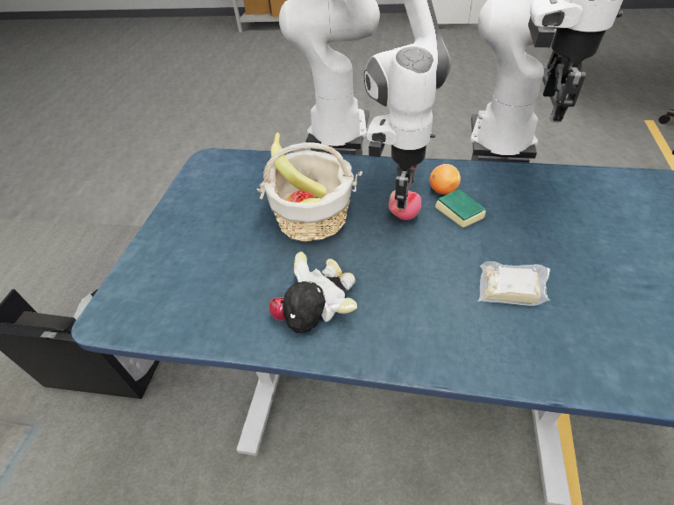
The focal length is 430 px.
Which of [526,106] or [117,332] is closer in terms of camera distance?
[117,332]

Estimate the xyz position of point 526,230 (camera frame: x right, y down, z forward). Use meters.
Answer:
(0.451, -0.053, 1.021)

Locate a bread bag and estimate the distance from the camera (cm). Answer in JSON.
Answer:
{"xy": [505, 280], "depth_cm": 86.8}

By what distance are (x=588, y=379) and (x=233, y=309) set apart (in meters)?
0.689

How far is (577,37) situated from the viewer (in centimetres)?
70.9

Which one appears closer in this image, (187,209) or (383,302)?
(383,302)

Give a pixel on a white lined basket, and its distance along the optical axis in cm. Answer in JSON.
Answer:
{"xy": [319, 217], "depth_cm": 94.2}

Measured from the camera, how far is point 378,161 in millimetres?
1247

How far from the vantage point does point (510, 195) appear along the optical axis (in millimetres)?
1112

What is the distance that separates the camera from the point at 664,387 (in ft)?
2.427

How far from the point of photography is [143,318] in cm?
90.6

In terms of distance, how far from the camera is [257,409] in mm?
1551

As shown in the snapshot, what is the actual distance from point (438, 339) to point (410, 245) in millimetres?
257

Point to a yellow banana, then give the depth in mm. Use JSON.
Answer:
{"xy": [285, 169], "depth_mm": 1020}

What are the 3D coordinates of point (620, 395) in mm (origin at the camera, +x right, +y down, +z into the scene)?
(486, 246, 735)

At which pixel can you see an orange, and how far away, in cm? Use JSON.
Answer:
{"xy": [444, 175], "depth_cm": 107.8}

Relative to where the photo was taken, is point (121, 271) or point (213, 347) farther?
point (121, 271)

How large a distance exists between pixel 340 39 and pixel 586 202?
2.459 ft

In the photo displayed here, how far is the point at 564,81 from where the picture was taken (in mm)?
773

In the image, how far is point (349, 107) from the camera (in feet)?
4.080

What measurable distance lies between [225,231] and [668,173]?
1.171 meters
